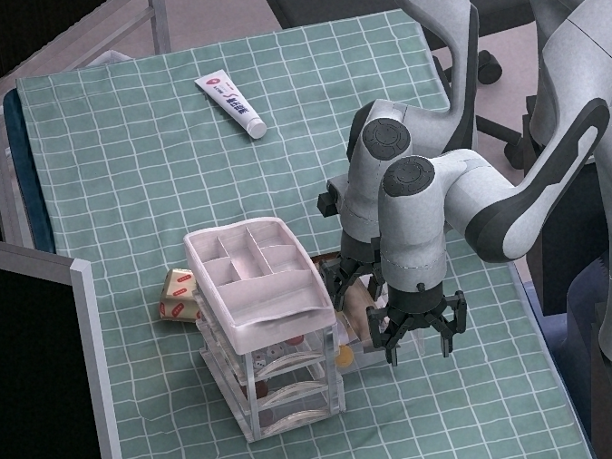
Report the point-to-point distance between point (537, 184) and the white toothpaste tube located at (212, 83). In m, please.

approximately 1.22 m

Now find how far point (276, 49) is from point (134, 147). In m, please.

approximately 0.33 m

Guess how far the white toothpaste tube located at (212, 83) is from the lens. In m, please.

approximately 5.04 m

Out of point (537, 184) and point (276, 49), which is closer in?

point (537, 184)

